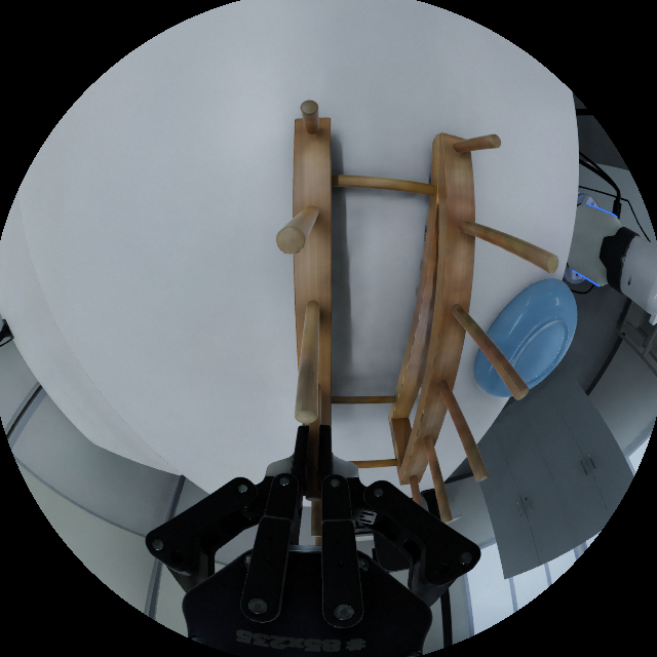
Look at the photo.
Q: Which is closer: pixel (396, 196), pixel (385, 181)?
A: Pixel (385, 181).
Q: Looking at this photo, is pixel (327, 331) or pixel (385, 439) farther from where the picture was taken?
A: Pixel (385, 439) is the farther one.
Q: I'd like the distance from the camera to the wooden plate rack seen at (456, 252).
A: Somewhere near 13 cm.
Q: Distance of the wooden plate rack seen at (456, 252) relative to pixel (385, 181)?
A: About 7 cm apart.
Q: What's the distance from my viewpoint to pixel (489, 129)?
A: That's 11 cm.
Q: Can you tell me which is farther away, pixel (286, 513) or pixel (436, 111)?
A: The farther one is pixel (436, 111).
